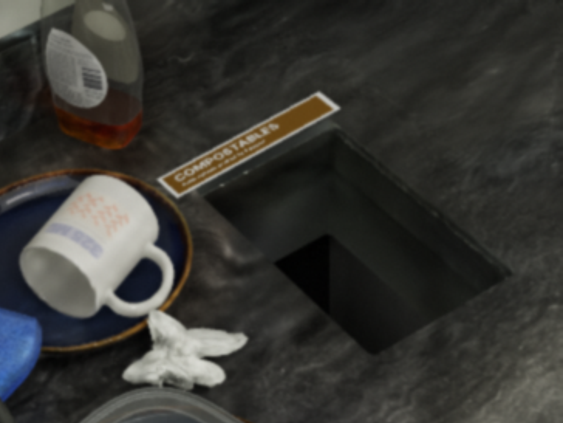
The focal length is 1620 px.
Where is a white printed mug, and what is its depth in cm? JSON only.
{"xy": [93, 228], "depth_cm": 133.3}
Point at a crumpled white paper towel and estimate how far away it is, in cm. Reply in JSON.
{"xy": [169, 346], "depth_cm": 130.7}
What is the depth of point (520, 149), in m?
1.463
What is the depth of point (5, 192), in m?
1.467
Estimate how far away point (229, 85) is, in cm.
156.9
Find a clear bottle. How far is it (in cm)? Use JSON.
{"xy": [88, 36], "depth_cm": 142.7}
